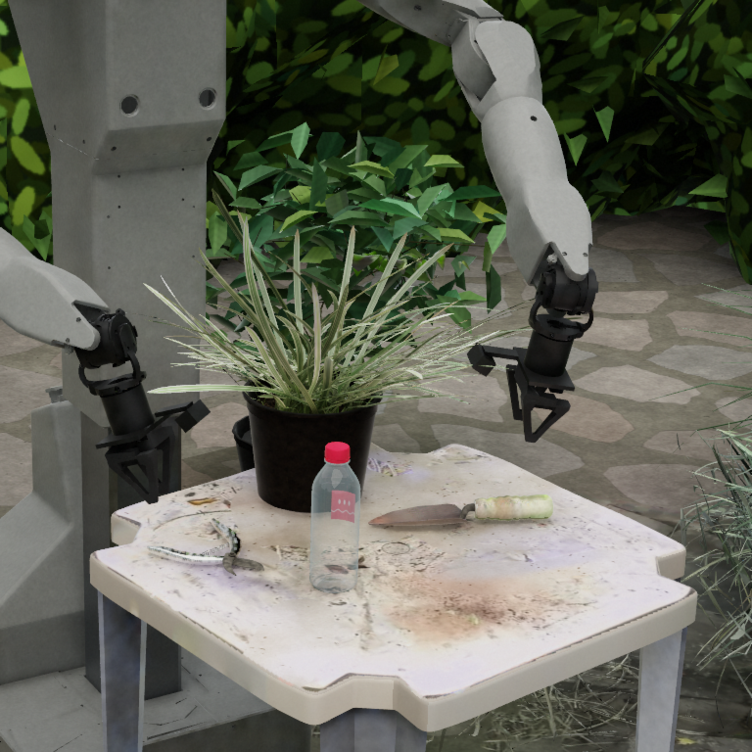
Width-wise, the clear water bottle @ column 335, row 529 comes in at 6 cm.
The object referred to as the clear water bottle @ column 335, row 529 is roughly 17 cm long.
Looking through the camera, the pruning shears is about 255 cm away.
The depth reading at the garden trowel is 270 cm.
